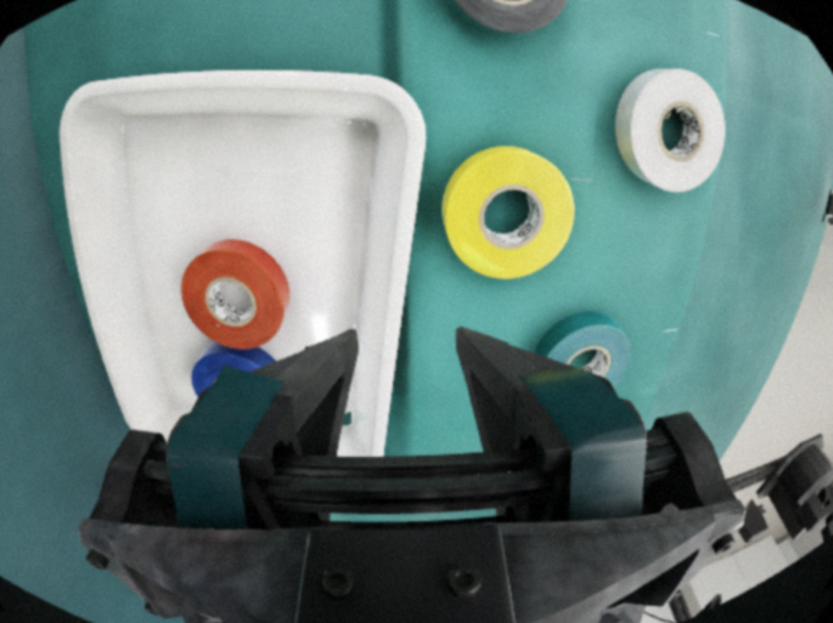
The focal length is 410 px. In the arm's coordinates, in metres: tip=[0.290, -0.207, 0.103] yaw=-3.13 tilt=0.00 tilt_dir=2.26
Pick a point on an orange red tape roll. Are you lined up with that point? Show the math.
Orange red tape roll: pixel (194, 285)
Going straight down, the gripper lands at: (405, 276)
Gap right in the image ≈ -0.140 m
Gap up in the image ≈ -0.011 m
Image right, in the arm's axes = (cos(yaw), sin(yaw)) = (cos(-3.13), sin(-3.13)) = (-1.000, -0.012)
Image up, in the arm's axes = (-sin(yaw), cos(yaw)) = (0.012, -1.000)
Move = gap right * image right + gap up * image up = -0.140 * (-1.000, -0.012) + (-0.011) * (0.012, -1.000) = (0.140, 0.013) m
Target = tip + move = (0.290, -0.207) + (0.140, 0.013) = (0.430, -0.194) m
Length of the move = sqrt(0.140^2 + 0.013^2) = 0.141 m
Lined up (within 0.02 m)? 0.141 >= 0.02, so no
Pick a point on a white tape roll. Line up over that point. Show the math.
White tape roll: pixel (664, 168)
Going straight down, the gripper lands at: (405, 276)
Gap right in the image ≈ 0.157 m
Gap up in the image ≈ 0.062 m
Image right, in the arm's axes = (cos(yaw), sin(yaw)) = (cos(-3.13), sin(-3.13)) = (-1.000, -0.012)
Image up, in the arm's axes = (-sin(yaw), cos(yaw)) = (0.012, -1.000)
Move = gap right * image right + gap up * image up = 0.157 * (-1.000, -0.012) + 0.062 * (0.012, -1.000) = (-0.156, -0.064) m
Target = tip + move = (0.290, -0.207) + (-0.156, -0.064) = (0.134, -0.271) m
Length of the move = sqrt((-0.156)^2 + (-0.064)^2) = 0.169 m
Lined up to begin with (within 0.02 m)? 0.169 >= 0.02, so no
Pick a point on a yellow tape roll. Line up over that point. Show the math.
Yellow tape roll: pixel (545, 182)
Going straight down, the gripper lands at: (405, 276)
Gap right in the image ≈ 0.078 m
Gap up in the image ≈ 0.049 m
Image right, in the arm's axes = (cos(yaw), sin(yaw)) = (cos(-3.13), sin(-3.13)) = (-1.000, -0.012)
Image up, in the arm's axes = (-sin(yaw), cos(yaw)) = (0.012, -1.000)
Move = gap right * image right + gap up * image up = 0.078 * (-1.000, -0.012) + 0.049 * (0.012, -1.000) = (-0.077, -0.050) m
Target = tip + move = (0.290, -0.207) + (-0.077, -0.050) = (0.213, -0.257) m
Length of the move = sqrt((-0.077)^2 + (-0.050)^2) = 0.092 m
Lined up to begin with (within 0.02 m)? 0.092 >= 0.02, so no
